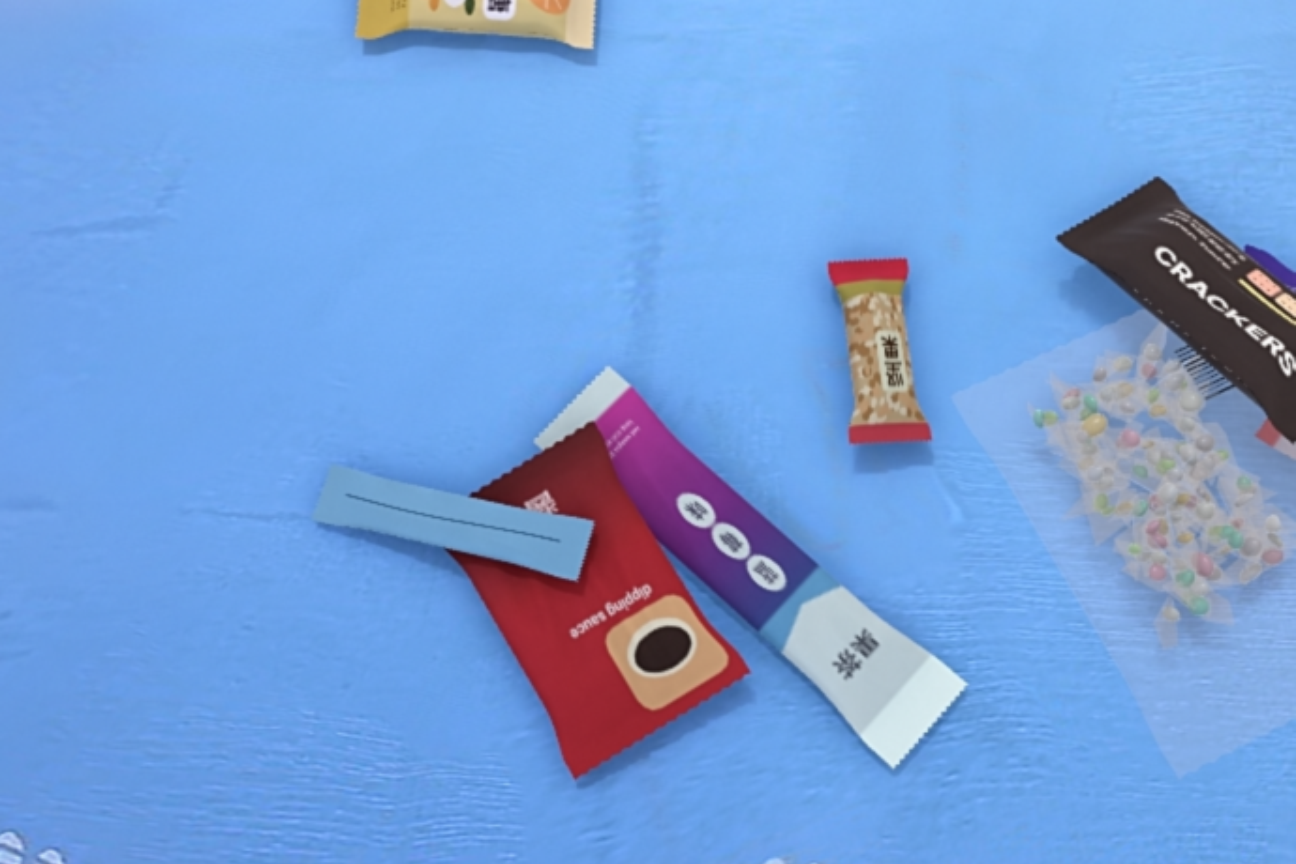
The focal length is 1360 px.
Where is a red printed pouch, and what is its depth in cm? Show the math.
Position in the image: (600, 697)
Edge pixels: (509, 645), (662, 551)
Apparent size = √((662 − 509)² + (645 − 551)²) = 180 px
Physical size ≈ 5.9 cm
Depth = focal length × physical size ÷ apparent size = 1360 × 5.9 ÷ 180 = 44.6 cm
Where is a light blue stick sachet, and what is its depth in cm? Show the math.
Position in the image: (367, 506)
Edge pixels: (321, 490), (585, 551)
Apparent size = √((585 − 321)² + (551 − 490)²) = 271 px
Physical size ≈ 9.4 cm
Depth = focal length × physical size ÷ apparent size = 1360 × 9.4 ÷ 271 = 47.2 cm
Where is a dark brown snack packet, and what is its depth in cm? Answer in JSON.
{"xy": [1152, 254], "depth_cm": 45.9}
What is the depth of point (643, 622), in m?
0.437
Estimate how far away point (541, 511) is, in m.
0.448
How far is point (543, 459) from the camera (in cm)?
45.7
